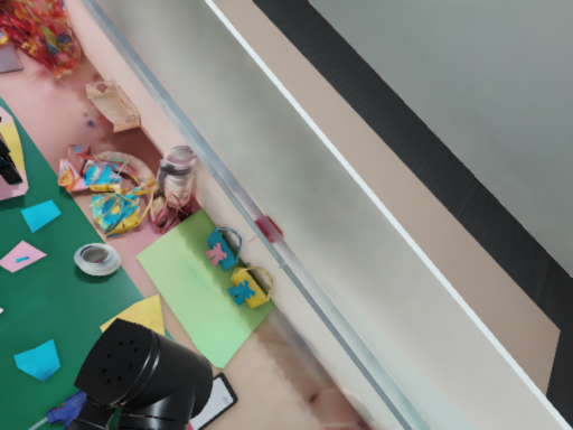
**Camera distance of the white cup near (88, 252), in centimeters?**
75.2 cm.

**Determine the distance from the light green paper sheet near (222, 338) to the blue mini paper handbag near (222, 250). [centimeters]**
23.7 cm.

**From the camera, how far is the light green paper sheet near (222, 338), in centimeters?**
78.4 cm.

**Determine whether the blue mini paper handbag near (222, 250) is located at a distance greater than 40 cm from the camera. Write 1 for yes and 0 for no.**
1

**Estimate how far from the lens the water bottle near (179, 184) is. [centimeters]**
76.2 cm.

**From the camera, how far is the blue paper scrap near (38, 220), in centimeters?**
74.3 cm.

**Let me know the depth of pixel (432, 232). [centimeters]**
124.8 cm.

